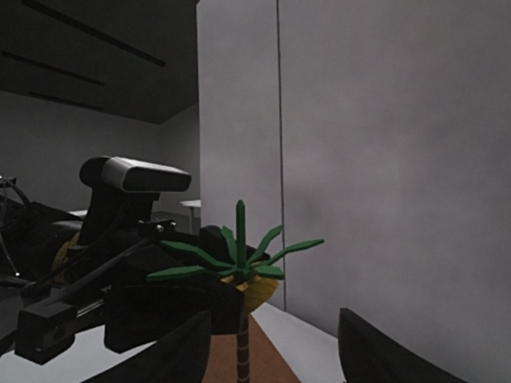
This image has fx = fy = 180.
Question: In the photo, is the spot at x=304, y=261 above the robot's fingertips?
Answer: Yes

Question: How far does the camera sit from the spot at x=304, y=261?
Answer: 0.417 metres

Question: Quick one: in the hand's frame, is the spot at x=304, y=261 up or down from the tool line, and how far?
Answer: Down: 0.066 metres

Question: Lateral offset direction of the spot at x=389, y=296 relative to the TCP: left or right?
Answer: Right

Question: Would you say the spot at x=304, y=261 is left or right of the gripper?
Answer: Right

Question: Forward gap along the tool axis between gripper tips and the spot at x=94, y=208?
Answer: 0.044 metres

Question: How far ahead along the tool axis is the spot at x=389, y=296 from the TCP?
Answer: 0.242 metres

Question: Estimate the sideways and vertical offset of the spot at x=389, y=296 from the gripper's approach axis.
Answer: Right: 0.203 metres, down: 0.096 metres

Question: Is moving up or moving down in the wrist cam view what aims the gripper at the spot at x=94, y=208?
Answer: Up

